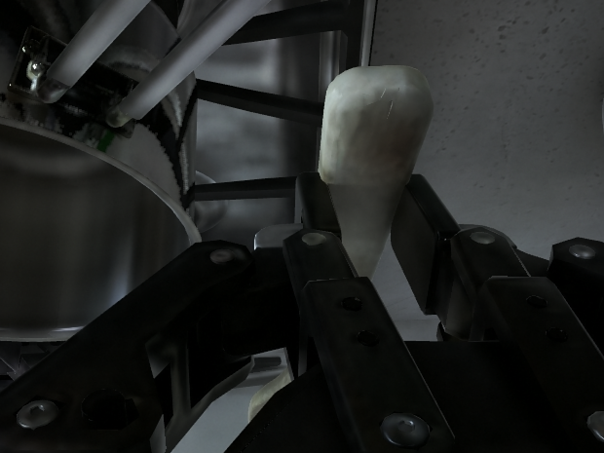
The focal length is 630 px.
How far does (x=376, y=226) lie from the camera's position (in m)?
0.178

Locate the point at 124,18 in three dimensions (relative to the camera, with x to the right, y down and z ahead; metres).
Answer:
(-0.043, -0.050, 0.151)

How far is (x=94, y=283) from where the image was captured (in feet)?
1.046

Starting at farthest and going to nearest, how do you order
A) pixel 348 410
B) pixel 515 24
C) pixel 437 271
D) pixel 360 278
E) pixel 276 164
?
pixel 276 164 → pixel 515 24 → pixel 437 271 → pixel 360 278 → pixel 348 410

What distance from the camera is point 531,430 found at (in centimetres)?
8.1

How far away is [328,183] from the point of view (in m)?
0.159

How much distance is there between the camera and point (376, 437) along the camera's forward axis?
0.074 m

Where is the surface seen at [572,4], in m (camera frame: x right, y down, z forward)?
(0.145, -0.119, 0.344)

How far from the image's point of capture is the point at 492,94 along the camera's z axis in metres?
0.401

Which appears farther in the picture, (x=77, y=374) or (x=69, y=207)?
(x=69, y=207)

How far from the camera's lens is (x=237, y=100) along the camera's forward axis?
32.6cm

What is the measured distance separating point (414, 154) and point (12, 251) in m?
0.252

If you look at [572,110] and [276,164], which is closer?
[572,110]

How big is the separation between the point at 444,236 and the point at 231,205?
410 mm

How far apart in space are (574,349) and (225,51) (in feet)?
1.109

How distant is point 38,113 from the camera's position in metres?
0.188

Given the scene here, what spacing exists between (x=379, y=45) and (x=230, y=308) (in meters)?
0.276

